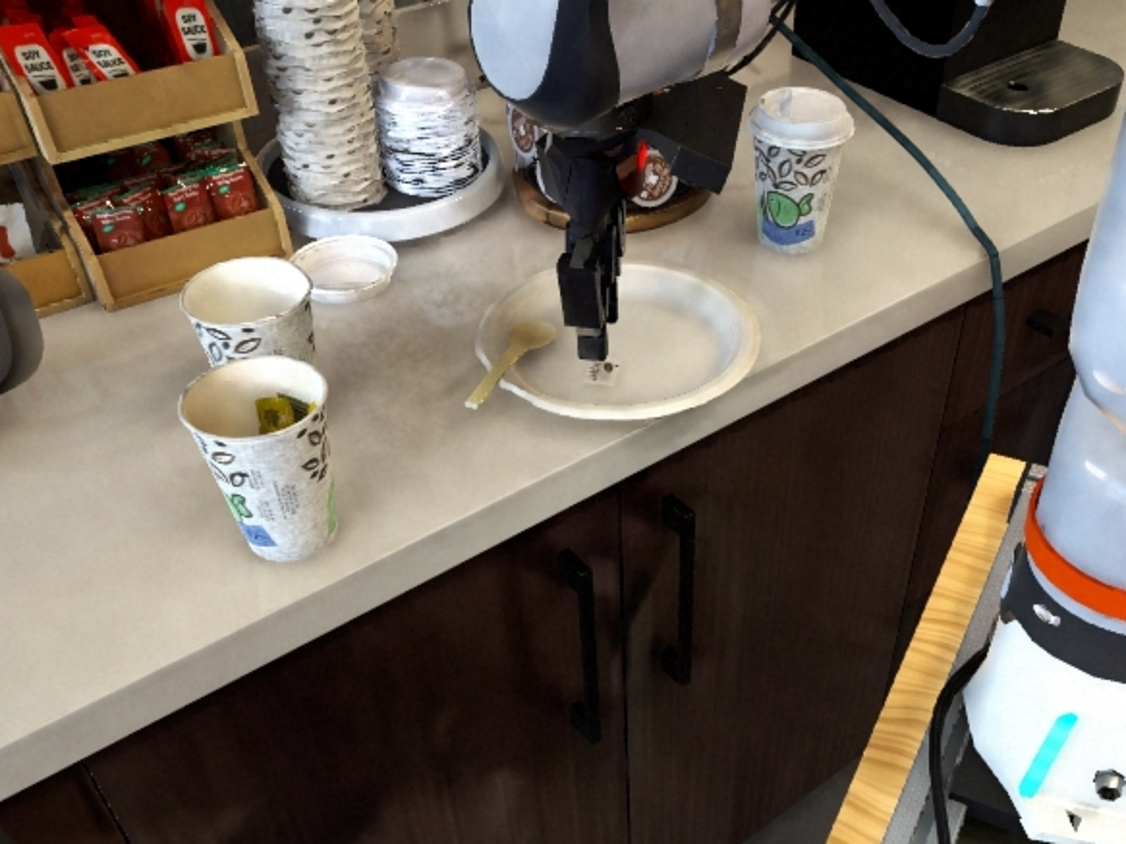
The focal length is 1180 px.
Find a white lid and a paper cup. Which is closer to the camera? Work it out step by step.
White lid: pixel (360, 273), depth ≈ 104.2 cm
Paper cup: pixel (294, 478), depth ≈ 73.1 cm
Depths: 73.1 < 104.2
Answer: paper cup
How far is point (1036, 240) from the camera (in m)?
1.124
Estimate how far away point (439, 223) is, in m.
1.076
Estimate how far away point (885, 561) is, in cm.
132.0
